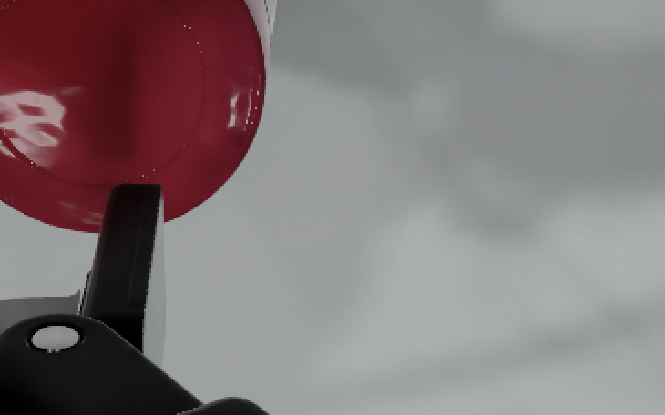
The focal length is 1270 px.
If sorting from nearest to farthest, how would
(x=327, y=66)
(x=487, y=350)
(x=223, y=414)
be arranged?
(x=223, y=414)
(x=327, y=66)
(x=487, y=350)

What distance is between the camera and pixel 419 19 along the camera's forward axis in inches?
11.82

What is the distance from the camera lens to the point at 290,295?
0.33 meters

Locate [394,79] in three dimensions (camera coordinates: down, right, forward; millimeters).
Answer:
(-31, 15, 306)

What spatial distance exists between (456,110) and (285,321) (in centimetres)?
7.2

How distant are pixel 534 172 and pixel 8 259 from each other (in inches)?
5.33

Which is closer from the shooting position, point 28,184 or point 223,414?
point 223,414

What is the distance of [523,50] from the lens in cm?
30.4

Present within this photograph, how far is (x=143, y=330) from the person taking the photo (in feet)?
0.40

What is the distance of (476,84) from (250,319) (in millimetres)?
85

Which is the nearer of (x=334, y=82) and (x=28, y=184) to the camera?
(x=28, y=184)

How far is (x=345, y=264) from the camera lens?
32.6 cm

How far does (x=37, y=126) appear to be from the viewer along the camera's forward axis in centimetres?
18.1

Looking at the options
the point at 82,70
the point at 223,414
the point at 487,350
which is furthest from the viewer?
the point at 487,350

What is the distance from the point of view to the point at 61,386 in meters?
0.10

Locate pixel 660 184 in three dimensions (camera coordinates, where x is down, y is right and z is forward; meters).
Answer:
(-0.006, 0.081, 0.319)

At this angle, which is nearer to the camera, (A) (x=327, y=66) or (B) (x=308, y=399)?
(A) (x=327, y=66)

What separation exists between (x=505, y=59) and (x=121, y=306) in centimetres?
19.7

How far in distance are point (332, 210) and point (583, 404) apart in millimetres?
88

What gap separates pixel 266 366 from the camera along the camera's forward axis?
33.8 cm

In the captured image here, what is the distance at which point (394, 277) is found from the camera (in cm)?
32.8

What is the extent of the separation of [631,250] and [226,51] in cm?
17.7

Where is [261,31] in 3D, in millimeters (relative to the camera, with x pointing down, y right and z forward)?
(-25, -10, 182)
